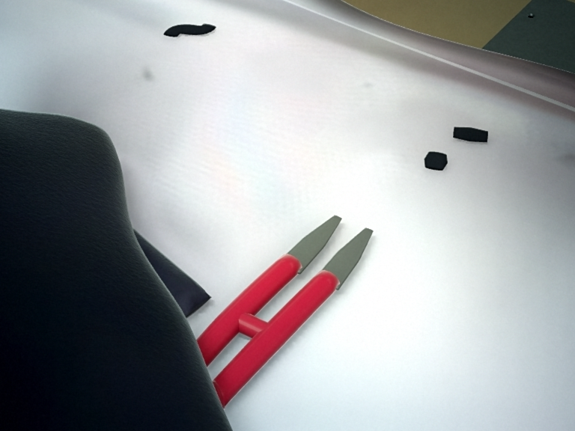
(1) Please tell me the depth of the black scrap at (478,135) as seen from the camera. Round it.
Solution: 52 centimeters
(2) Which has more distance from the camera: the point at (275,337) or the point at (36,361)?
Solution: the point at (275,337)
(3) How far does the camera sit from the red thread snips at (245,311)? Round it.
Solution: 42 centimeters
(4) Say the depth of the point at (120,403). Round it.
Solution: 33 centimeters
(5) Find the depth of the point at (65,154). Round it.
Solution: 43 centimeters
